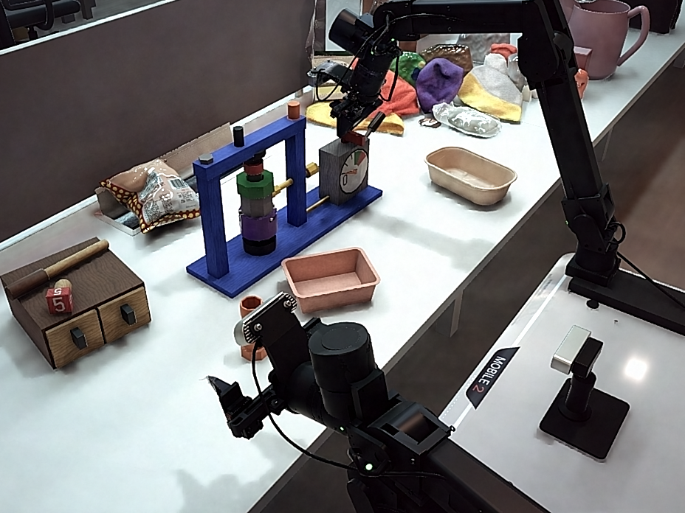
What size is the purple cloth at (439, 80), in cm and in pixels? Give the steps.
Actual size ≈ 14.4 cm
Edge pixels: (423, 111), (450, 61)
Size in pixels = √((450 - 423)² + (111 - 61)²) = 57 px
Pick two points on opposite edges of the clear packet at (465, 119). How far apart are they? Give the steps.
Actual size ≈ 16.5 cm
Edge pixels: (433, 108), (499, 131)
Size in pixels = √((499 - 433)² + (131 - 108)²) = 70 px
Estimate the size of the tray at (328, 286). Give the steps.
Actual size ≈ 14.1 cm
Edge pixels: (290, 286), (376, 270)
Size in pixels = √((376 - 290)² + (286 - 270)²) = 87 px
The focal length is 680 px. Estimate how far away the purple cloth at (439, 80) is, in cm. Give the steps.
Distance from the camera = focal length · actual size / size in pixels = 680 · 14.4 / 57 = 171.8 cm
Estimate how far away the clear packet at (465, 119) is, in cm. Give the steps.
Distance from the camera = focal length · actual size / size in pixels = 680 · 16.5 / 70 = 160.3 cm
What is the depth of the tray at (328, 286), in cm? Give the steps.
Distance from the camera = focal length · actual size / size in pixels = 680 · 14.1 / 87 = 110.2 cm
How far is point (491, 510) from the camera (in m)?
0.547
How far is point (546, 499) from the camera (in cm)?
79.9
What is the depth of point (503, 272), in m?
2.365
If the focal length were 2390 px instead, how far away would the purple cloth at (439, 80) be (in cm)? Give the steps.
Distance from the camera = focal length · actual size / size in pixels = 2390 · 14.4 / 57 = 603.8 cm
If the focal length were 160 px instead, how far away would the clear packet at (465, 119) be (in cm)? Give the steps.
Distance from the camera = focal length · actual size / size in pixels = 160 · 16.5 / 70 = 37.7 cm
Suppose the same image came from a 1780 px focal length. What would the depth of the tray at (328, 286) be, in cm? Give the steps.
Distance from the camera = focal length · actual size / size in pixels = 1780 · 14.1 / 87 = 288.5 cm
